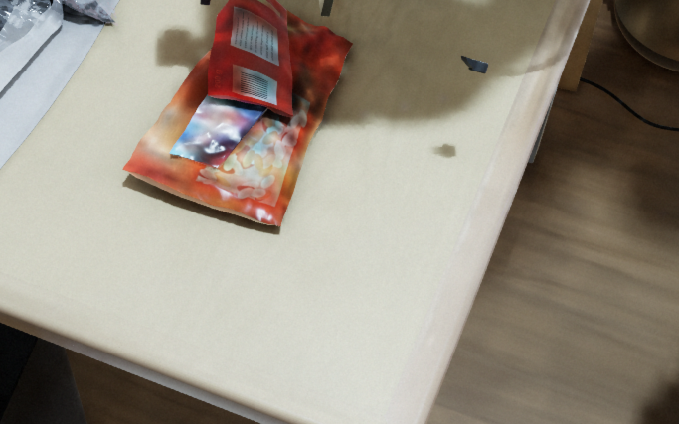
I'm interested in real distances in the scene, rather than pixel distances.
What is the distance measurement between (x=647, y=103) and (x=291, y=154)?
1176 mm

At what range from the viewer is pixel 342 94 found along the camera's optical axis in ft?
2.994

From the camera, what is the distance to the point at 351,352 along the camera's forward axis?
2.551 ft

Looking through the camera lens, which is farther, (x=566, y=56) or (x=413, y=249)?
(x=566, y=56)

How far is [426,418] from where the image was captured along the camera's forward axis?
75.6 centimetres

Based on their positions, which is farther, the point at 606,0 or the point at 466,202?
the point at 606,0

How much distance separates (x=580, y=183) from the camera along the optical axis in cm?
177.7

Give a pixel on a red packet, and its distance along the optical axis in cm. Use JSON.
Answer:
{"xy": [265, 70], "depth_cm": 86.6}

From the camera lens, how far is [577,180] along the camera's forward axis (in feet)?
5.842

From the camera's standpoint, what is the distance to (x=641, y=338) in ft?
5.312

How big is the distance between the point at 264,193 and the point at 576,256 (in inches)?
38.25

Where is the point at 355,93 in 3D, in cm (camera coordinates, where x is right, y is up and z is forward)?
(1.3, 9.9, 91.3)

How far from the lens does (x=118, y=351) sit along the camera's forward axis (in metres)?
0.776

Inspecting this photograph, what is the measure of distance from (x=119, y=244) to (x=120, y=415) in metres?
0.773

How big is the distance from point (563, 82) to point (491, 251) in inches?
43.30

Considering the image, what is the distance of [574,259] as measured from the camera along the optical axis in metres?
1.695

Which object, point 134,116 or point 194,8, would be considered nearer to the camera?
point 134,116

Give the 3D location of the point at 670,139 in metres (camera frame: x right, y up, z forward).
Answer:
(0.556, 0.122, 1.831)
